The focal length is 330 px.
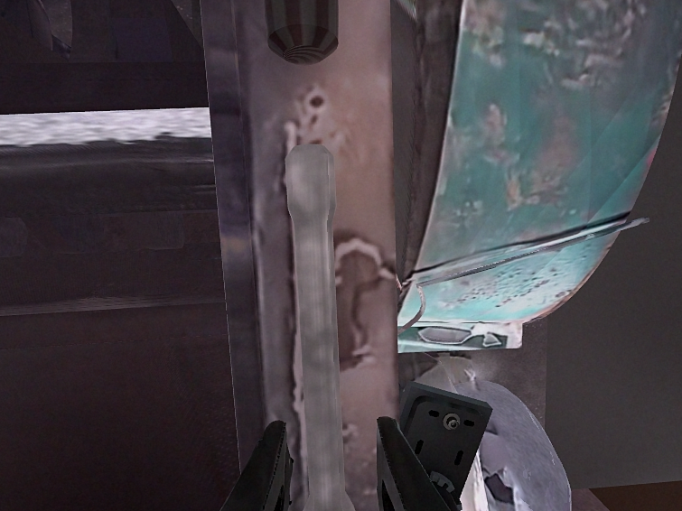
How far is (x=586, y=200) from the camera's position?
21.8 cm

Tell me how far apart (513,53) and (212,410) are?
0.297 meters

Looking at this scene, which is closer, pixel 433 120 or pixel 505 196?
pixel 433 120

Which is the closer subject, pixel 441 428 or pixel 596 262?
pixel 596 262

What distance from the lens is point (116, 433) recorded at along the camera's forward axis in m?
0.212

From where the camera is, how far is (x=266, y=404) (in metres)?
0.116

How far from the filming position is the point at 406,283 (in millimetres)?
262

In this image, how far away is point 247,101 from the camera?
0.343ft

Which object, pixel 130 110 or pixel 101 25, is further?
pixel 101 25

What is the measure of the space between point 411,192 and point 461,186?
0.105 ft

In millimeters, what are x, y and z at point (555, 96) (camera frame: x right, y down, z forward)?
(125, -93, 191)

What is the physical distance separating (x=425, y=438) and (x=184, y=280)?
410 mm

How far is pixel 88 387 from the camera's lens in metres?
0.275

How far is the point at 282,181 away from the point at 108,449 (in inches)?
8.11

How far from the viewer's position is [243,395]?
11.3 centimetres

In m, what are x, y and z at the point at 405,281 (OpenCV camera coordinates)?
(0.051, 0.020, 0.260)

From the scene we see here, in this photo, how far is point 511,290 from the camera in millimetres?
273
